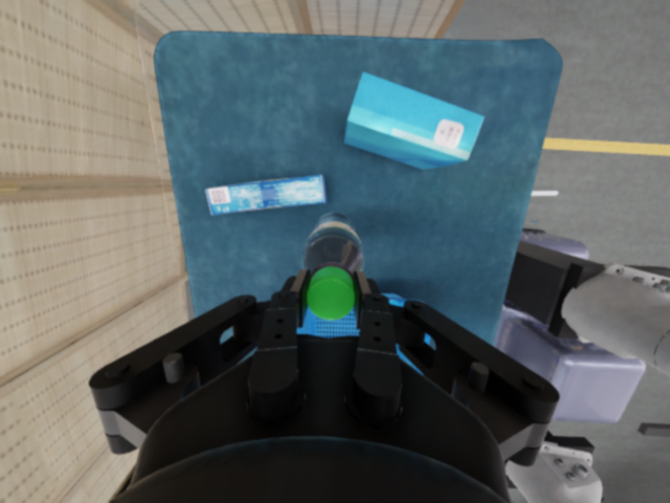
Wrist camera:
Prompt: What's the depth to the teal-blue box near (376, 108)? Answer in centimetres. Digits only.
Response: 27.1

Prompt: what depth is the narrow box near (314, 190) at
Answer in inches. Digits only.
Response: 16.2

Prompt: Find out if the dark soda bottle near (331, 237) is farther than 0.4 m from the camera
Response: No.

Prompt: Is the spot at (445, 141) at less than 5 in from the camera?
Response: No.

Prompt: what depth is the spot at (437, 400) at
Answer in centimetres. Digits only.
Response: 6.1

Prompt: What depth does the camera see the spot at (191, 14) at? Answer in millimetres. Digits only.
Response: 676

